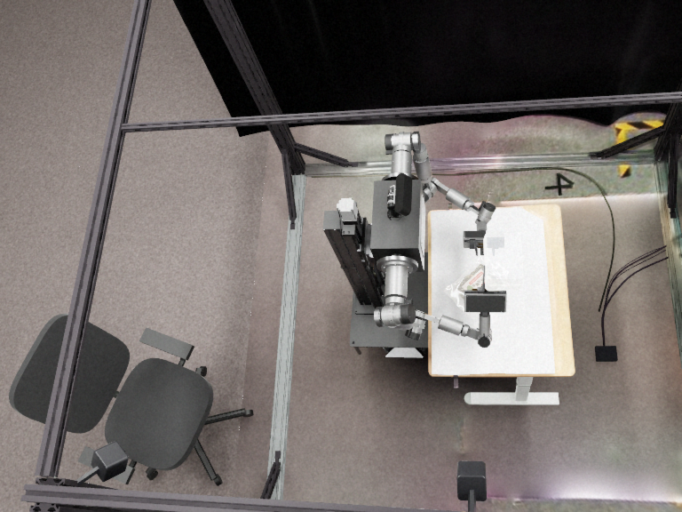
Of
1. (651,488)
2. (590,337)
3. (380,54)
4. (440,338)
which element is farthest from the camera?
(380,54)

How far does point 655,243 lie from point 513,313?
1.175 m

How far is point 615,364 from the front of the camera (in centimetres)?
344.9

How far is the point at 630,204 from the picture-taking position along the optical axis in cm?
376.8

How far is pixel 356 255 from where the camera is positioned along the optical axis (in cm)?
282.3

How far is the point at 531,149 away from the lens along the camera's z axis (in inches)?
158.15

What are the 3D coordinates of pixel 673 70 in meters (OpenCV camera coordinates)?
(1.741, -0.969, 3.638)

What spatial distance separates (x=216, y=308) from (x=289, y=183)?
83.8 centimetres

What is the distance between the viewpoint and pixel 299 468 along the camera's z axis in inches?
139.54

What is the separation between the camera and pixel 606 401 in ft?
11.119

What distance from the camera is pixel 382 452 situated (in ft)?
11.479

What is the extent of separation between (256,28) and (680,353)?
272.8 centimetres

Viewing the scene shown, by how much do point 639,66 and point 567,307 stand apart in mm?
1511

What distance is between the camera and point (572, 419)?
11.112ft

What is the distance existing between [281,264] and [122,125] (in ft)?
6.619

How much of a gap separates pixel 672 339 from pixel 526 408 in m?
0.803

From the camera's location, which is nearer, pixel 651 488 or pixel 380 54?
pixel 651 488

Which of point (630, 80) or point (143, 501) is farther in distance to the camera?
point (630, 80)

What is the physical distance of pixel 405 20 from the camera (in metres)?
3.558

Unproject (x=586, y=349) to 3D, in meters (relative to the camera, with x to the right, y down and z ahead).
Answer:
(1.239, 0.473, 3.506)

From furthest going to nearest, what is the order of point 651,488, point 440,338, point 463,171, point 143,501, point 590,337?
1. point 463,171
2. point 590,337
3. point 651,488
4. point 440,338
5. point 143,501

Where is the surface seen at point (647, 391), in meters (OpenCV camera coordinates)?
(1.488, 0.657, 3.371)

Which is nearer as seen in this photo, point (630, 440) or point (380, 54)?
point (630, 440)
